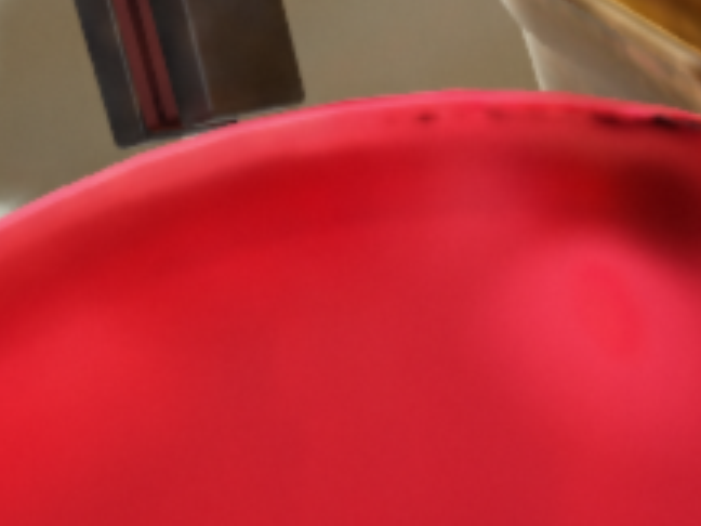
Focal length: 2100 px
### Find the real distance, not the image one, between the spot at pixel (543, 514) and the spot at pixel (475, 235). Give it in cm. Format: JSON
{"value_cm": 3.7}

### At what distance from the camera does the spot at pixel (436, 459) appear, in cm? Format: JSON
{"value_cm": 25.4}

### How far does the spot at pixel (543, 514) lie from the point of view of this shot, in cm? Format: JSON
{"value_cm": 25.4}

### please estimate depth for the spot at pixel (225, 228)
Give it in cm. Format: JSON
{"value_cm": 24.2}

